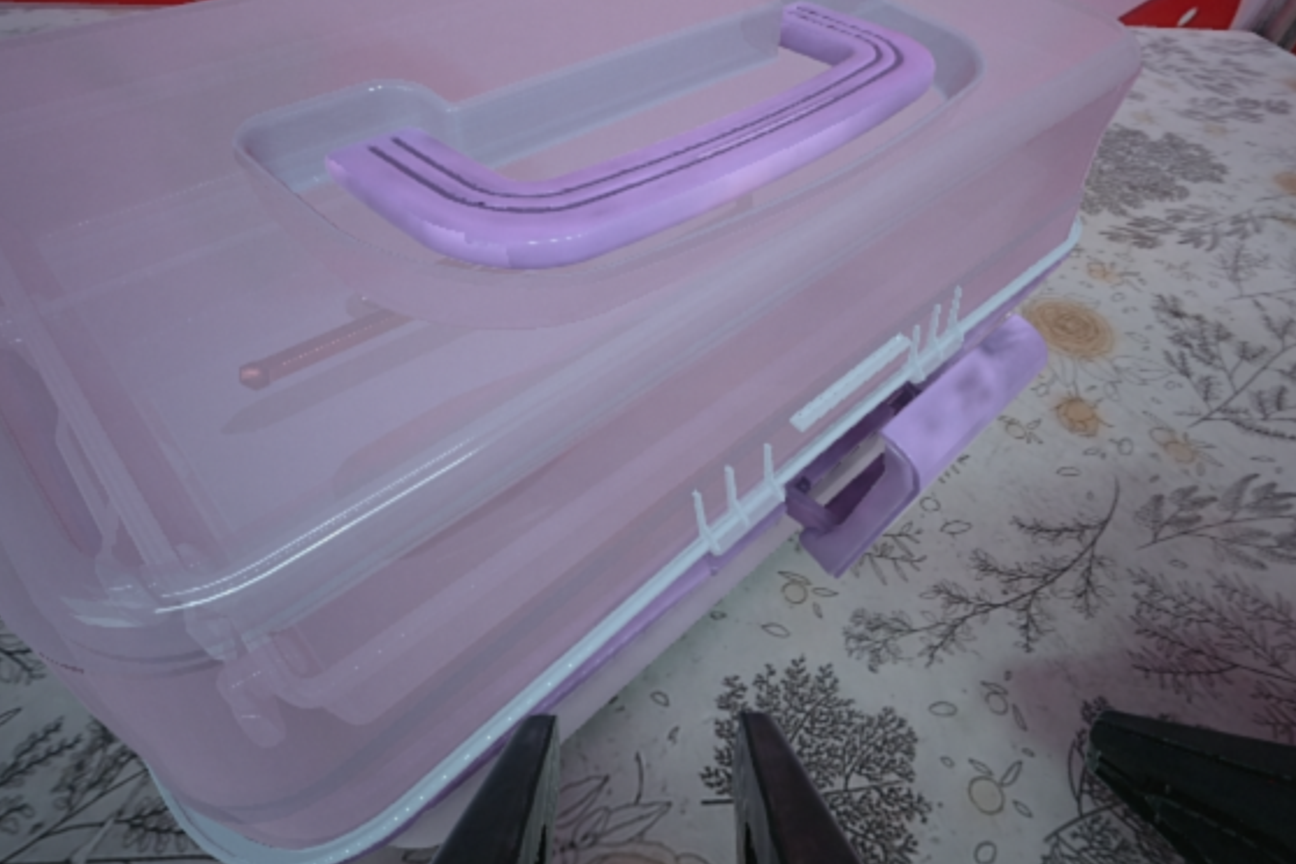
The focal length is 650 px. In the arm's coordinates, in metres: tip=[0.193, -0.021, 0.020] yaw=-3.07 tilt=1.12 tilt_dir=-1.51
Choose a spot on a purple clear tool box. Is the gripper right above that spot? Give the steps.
Purple clear tool box: at (370, 344)
Spot straight below the gripper: (638, 826)
Gap right in the image ~ -0.036 m
Gap up in the image ~ 0.035 m
Image right, in the arm's axes = (cos(yaw), sin(yaw)) = (cos(-3.07), sin(-3.07)) = (-0.997, -0.072)
Image up, in the arm's axes = (-sin(yaw), cos(yaw)) = (0.072, -0.997)
Move = gap right * image right + gap up * image up = -0.036 * (-0.997, -0.072) + 0.035 * (0.072, -0.997) = (0.038, -0.032) m
Goal = tip + move = (0.193, -0.021) + (0.038, -0.032) = (0.231, -0.053) m
Length of the move = sqrt(0.038**2 + (-0.032)**2) = 0.050 m
Lined up (within 0.02 m)? 0.050 >= 0.02, so no
